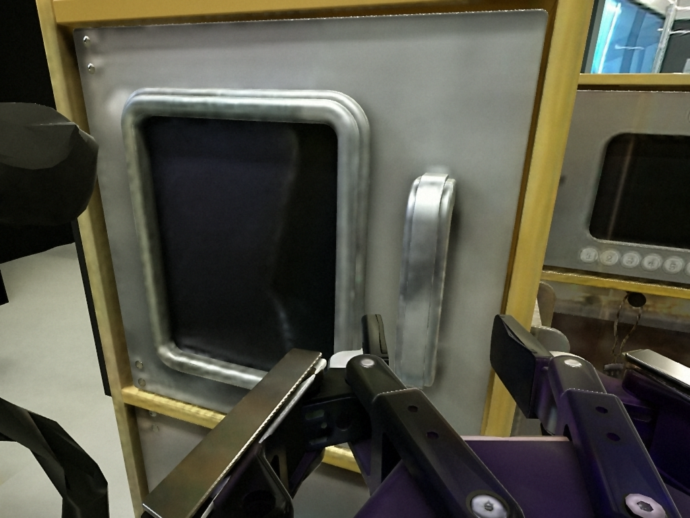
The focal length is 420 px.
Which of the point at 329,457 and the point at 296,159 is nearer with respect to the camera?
the point at 296,159

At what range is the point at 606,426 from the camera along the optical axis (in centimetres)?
8.7

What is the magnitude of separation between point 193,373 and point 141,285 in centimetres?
6.8

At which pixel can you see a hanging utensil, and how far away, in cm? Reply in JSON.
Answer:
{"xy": [616, 367], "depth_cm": 51.2}

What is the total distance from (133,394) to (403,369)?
0.224 meters

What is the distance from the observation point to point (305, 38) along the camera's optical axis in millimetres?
194

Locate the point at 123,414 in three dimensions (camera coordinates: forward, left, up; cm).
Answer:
(32.6, 17.2, -12.1)

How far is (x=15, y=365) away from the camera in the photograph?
1608 millimetres

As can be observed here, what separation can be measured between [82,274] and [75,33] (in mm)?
1272

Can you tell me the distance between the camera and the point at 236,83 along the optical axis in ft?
0.698

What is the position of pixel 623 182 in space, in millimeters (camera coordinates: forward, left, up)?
(373, -248, 68)

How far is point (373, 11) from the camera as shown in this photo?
7.51 inches

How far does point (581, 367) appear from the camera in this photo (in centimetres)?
11.8

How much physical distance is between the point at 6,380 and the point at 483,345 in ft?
6.184

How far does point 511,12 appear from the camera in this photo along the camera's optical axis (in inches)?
6.47

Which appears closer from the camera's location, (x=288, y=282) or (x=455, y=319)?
(x=455, y=319)

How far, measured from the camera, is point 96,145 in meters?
0.063

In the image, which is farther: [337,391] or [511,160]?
[511,160]
